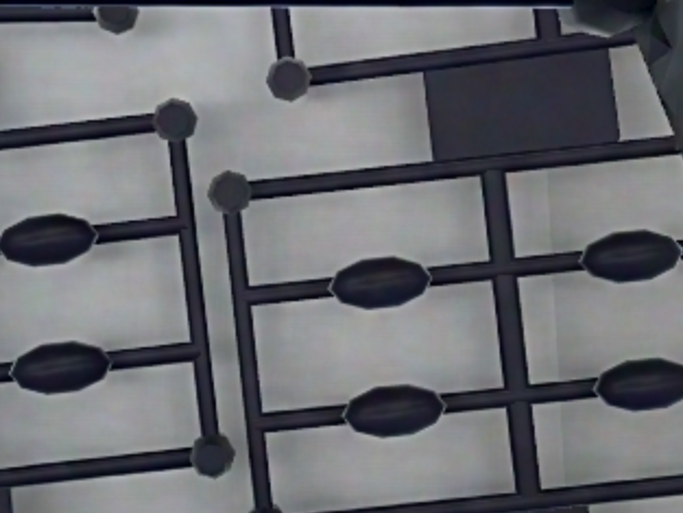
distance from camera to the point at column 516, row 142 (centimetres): 19.5
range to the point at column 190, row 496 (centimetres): 20.3
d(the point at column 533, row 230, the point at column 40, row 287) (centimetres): 5.9
